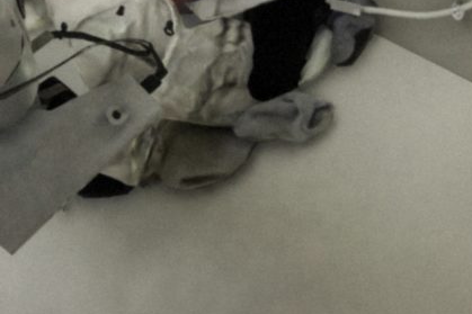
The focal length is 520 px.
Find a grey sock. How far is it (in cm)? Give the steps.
Position in the image: (222, 150)
Edge pixels: (149, 149), (243, 164)
Apparent size = √((243 − 149)² + (164 − 149)²) = 95 px
Actual size ≈ 9.5 cm
Depth = focal length × actual size ÷ apparent size = 520 × 9.5 ÷ 95 = 52.0 cm
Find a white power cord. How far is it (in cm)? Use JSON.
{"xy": [341, 6], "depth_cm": 56.6}
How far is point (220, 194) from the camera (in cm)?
52.0
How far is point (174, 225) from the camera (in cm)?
50.0
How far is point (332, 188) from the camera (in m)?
0.520
